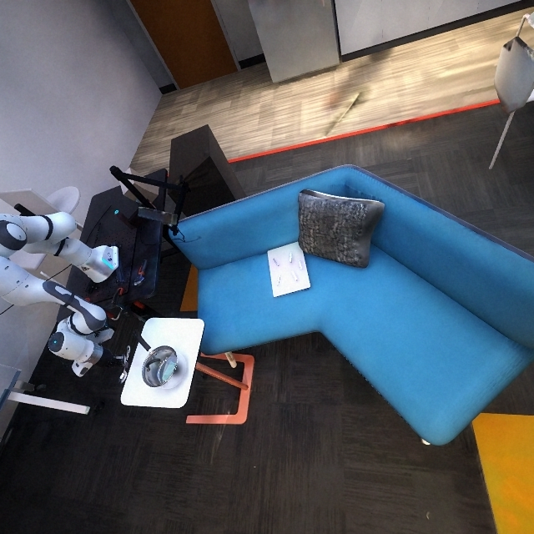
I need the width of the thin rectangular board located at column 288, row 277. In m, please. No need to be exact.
0.2 m
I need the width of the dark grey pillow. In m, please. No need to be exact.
0.4 m
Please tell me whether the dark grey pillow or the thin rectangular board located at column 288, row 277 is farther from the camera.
The thin rectangular board
